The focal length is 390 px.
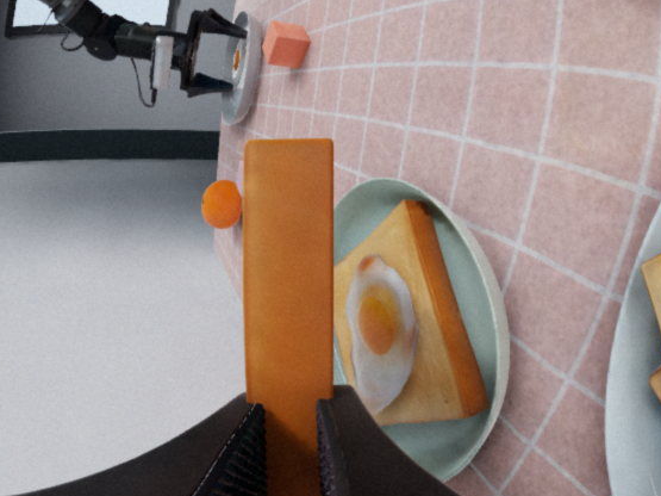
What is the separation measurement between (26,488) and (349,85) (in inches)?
17.79

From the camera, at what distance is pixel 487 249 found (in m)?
0.169

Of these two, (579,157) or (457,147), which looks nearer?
(579,157)

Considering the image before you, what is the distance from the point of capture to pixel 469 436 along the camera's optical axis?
0.565 ft

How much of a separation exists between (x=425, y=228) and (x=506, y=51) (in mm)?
96

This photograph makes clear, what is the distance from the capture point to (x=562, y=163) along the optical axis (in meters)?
0.130

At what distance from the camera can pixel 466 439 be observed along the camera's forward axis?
0.572 feet

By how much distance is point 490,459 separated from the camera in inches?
6.43

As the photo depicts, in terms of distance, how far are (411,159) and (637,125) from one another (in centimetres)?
13.1

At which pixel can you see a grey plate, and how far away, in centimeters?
(242, 101), 48.7 centimeters

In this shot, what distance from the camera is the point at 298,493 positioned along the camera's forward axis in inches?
2.57

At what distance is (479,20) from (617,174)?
0.336 ft

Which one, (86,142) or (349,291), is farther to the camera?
(86,142)

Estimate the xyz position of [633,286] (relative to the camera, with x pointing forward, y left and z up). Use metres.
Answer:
(0.089, -0.089, -0.012)

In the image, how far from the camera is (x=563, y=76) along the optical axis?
123 millimetres

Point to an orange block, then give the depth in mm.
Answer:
[291,45], 327 mm

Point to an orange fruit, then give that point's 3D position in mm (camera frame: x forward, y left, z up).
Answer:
(218, 215), at (537, 161, 47)

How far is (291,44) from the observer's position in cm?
32.6

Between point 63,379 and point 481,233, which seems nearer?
point 481,233

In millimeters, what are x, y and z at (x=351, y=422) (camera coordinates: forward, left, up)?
(55, -3, -27)
